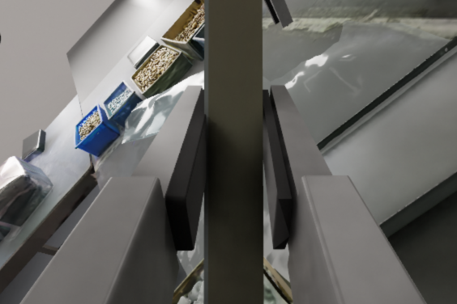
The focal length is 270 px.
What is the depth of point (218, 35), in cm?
6.3
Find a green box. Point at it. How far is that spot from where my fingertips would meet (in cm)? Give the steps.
Where the fingertips would meet: at (236, 107), depth ≈ 8.0 cm
Green box: at (172, 69), depth ≈ 65.2 cm
Forward = object depth − fingertip depth = 65.2 − 8.0 = 57.2 cm
Right of the fingertips ≈ -17.3 cm
Down from the fingertips ≈ -19.1 cm
Total distance = √(forward² + right² + down²) = √(57.2² + (-17.3)² + (-19.1)²) = 62.7 cm
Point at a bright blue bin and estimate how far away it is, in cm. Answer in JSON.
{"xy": [93, 145], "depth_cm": 68.9}
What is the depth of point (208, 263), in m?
0.062
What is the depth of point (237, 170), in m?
0.062
